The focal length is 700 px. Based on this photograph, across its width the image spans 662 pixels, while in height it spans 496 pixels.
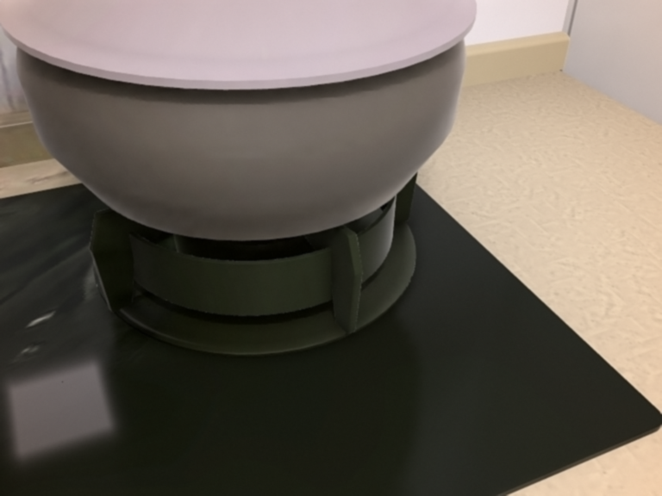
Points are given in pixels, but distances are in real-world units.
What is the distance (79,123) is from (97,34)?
0.043 meters

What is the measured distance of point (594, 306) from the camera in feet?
1.563

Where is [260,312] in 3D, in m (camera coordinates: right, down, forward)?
(-0.043, 0.039, 0.425)

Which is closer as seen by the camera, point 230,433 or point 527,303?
point 230,433

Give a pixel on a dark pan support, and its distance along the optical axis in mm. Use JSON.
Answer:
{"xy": [201, 286], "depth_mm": 416}

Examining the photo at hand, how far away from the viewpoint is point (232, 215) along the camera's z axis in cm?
35.3

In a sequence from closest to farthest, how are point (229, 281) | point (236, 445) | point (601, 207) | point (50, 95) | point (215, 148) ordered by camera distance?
point (215, 148)
point (50, 95)
point (236, 445)
point (229, 281)
point (601, 207)

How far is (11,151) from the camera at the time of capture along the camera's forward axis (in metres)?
0.608

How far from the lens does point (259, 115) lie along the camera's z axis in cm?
31.6

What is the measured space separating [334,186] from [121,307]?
183 millimetres

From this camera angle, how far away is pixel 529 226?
0.555 meters

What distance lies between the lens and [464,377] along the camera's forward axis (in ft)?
1.354

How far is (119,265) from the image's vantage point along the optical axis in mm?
432

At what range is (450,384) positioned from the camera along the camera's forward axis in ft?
1.338

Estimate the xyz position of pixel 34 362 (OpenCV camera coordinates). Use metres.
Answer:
(-0.176, 0.068, 0.415)

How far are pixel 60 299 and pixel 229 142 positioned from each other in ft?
0.693

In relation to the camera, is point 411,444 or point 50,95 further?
point 411,444

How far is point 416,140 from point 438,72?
0.036 metres
